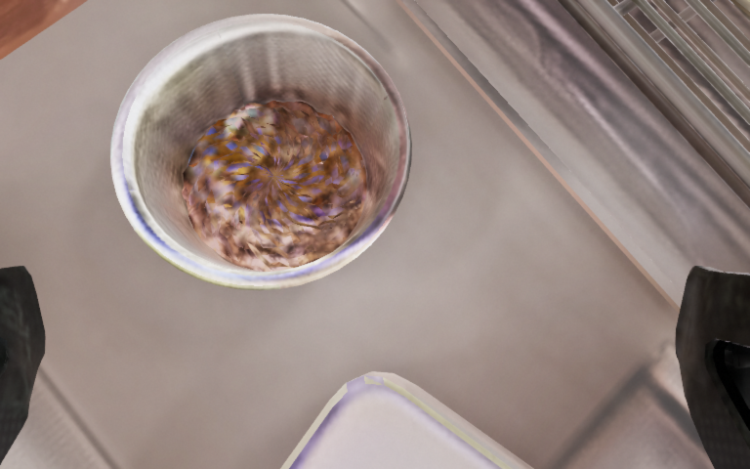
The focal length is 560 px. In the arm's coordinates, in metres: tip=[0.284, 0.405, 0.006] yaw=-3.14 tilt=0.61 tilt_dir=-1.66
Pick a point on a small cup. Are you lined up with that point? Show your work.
Small cup: at (217, 58)
Spot straight below the gripper: (345, 349)
Gap right in the picture ≈ -0.041 m
Gap up in the picture ≈ 0.084 m
Picture right, in the arm's axes = (cos(yaw), sin(yaw)) = (cos(-3.14), sin(-3.14)) = (-1.000, -0.002)
Picture up, in the arm's axes = (-sin(yaw), cos(yaw)) = (0.002, -1.000)
Move = gap right × picture right + gap up × picture up = -0.041 × (-1.000, -0.002) + 0.084 × (0.002, -1.000) = (0.041, -0.084) m
Goal = tip + move = (0.284, 0.405) + (0.041, -0.084) = (0.325, 0.321) m
Distance to move = √(0.041² + (-0.084)²) = 0.093 m
Lined up (within 0.02 m)? 0.093 ≥ 0.02, so no
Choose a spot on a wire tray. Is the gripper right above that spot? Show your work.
Wire tray: at (679, 89)
Spot straight below the gripper: (345, 349)
Gap right in the picture ≈ 0.092 m
Gap up in the picture ≈ 0.070 m
Picture right, in the arm's axes = (cos(yaw), sin(yaw)) = (cos(-3.14), sin(-3.14)) = (-1.000, -0.002)
Picture up, in the arm's axes = (-sin(yaw), cos(yaw)) = (0.002, -1.000)
Move = gap right × picture right + gap up × picture up = 0.092 × (-1.000, -0.002) + 0.070 × (0.002, -1.000) = (-0.092, -0.070) m
Goal = tip + move = (0.284, 0.405) + (-0.092, -0.070) = (0.192, 0.335) m
Distance to move = √((-0.092)² + (-0.070)²) = 0.116 m
Lined up (within 0.02 m)? 0.116 ≥ 0.02, so no
